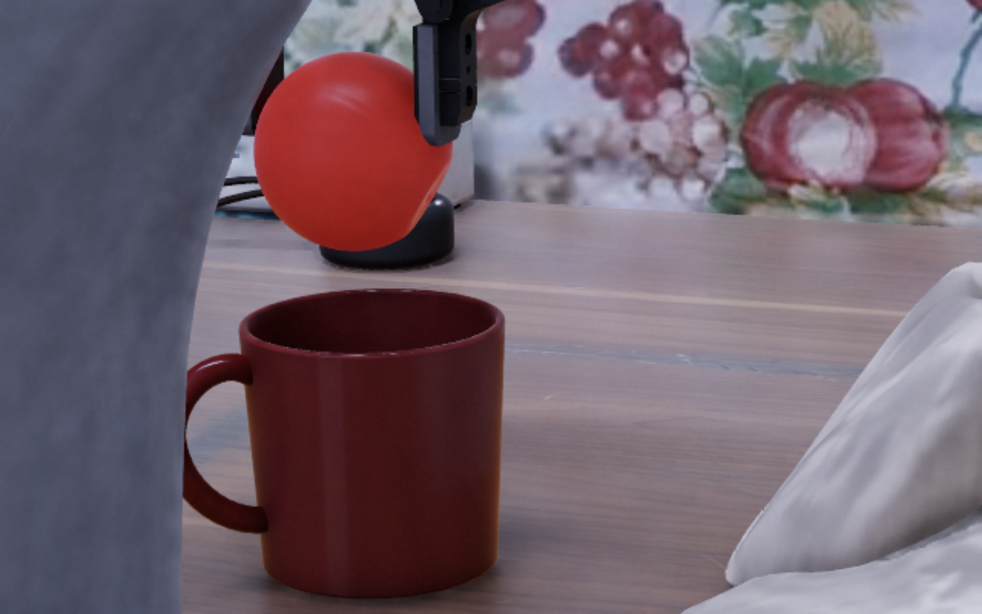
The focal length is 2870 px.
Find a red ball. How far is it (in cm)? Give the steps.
Pixel: (330, 141)
Edge pixels: (301, 66), (398, 240)
Apparent size = √((398 − 301)² + (240 − 66)²) = 199 px
True size ≈ 6.2 cm
Depth = focal length × true size ÷ apparent size = 2870 × 6.2 ÷ 199 = 89.4 cm
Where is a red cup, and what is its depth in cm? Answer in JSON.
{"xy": [398, 398], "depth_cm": 87.9}
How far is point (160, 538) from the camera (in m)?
0.365
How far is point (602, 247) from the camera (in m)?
1.365
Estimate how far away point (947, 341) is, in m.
0.841
